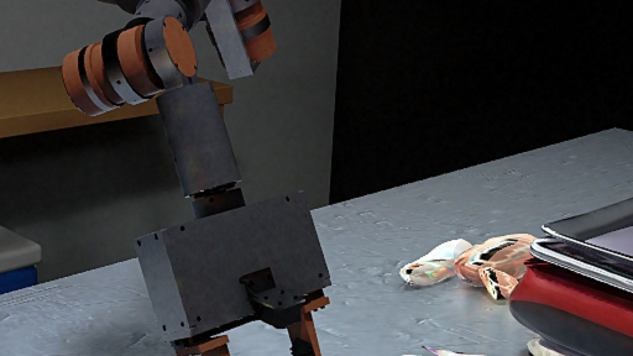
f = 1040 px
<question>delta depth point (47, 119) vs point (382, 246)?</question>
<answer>89.0 centimeters</answer>
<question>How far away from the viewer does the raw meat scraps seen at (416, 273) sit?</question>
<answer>122.3 centimeters</answer>
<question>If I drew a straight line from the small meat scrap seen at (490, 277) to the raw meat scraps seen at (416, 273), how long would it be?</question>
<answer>8.6 centimeters</answer>
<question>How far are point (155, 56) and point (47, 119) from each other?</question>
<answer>152.3 centimeters</answer>
